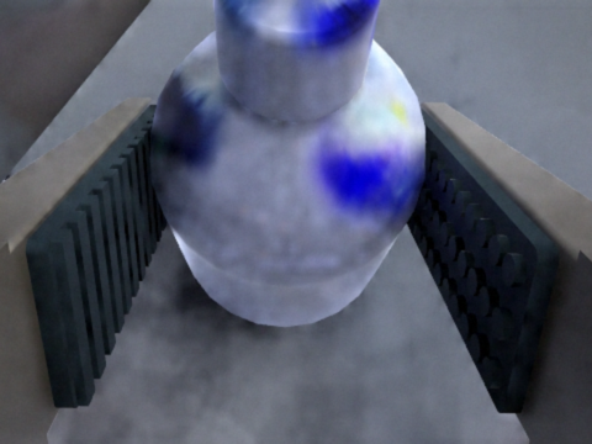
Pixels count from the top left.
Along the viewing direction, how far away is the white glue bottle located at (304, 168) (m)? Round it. 0.07
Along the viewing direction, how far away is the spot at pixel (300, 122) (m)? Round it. 0.07
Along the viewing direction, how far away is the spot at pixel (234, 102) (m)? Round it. 0.07
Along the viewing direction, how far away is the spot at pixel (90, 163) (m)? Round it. 0.07
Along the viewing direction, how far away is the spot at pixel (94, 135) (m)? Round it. 0.08
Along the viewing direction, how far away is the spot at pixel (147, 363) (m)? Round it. 0.13
